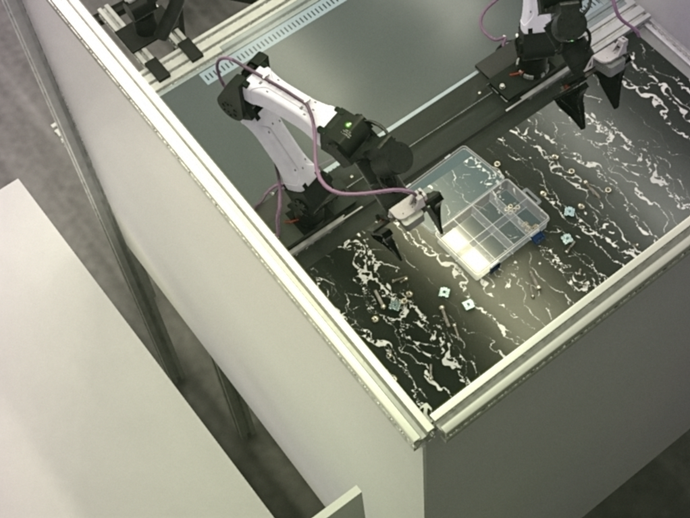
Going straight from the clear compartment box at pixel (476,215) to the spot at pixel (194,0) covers 1.71 metres.
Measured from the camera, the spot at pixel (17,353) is 2.59 metres away.
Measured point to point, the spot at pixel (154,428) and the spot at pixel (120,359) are 0.17 metres apart.
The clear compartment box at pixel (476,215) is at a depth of 2.66 metres.
